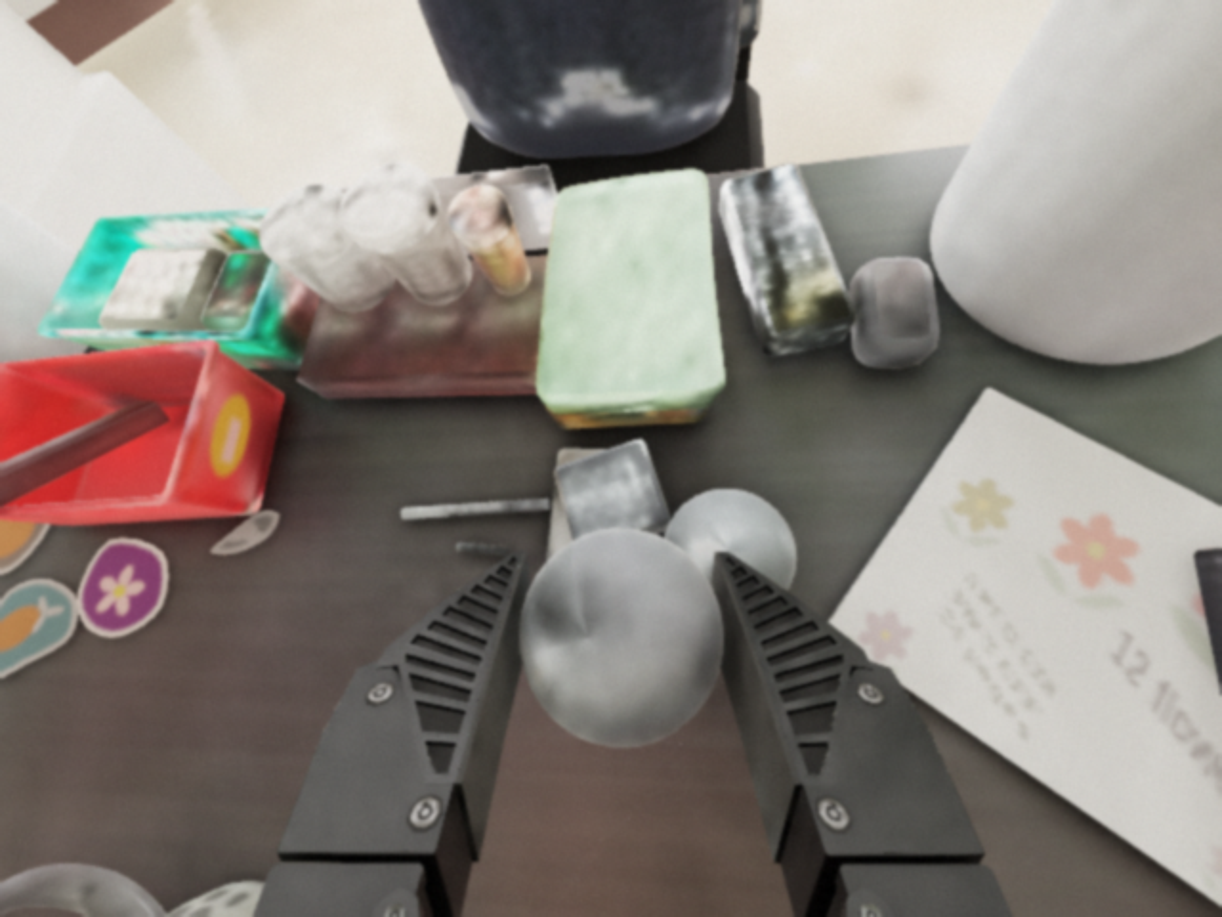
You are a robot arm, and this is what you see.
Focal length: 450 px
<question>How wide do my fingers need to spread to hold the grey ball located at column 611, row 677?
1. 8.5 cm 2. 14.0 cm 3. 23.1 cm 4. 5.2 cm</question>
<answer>4</answer>
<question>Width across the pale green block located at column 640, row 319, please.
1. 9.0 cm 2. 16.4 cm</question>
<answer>1</answer>
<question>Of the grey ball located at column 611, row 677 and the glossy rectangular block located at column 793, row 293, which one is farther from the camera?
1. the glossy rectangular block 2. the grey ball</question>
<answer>1</answer>
